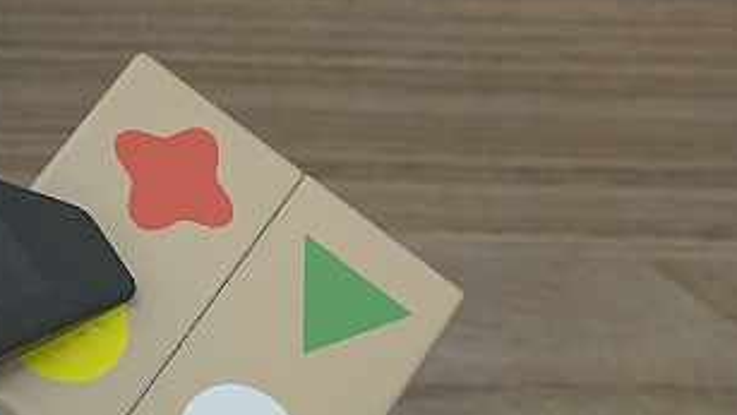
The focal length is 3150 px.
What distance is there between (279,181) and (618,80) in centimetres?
25.7

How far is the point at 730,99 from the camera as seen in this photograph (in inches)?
24.54

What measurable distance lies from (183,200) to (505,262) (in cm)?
23.5

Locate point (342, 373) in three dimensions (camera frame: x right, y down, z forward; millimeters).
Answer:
(-3, 19, 369)

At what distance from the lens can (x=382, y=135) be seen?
61.8cm

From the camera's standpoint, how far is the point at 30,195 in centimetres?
36.0

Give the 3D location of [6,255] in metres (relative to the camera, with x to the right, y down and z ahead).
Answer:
(-0.040, 0.005, 0.354)

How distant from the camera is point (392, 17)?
0.634 m

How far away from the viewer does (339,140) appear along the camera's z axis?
61.7 cm

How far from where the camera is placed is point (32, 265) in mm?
354

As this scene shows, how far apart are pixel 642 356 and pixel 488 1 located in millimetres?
88

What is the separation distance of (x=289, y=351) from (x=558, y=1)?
11.02 inches

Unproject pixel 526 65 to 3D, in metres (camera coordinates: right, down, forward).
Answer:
(0.032, -0.028, 0.628)

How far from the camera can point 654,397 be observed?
0.584m

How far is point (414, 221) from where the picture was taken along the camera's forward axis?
60.6 centimetres

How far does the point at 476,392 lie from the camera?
585 millimetres

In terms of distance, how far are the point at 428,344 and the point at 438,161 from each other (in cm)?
24.0

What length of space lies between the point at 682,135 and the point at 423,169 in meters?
0.052
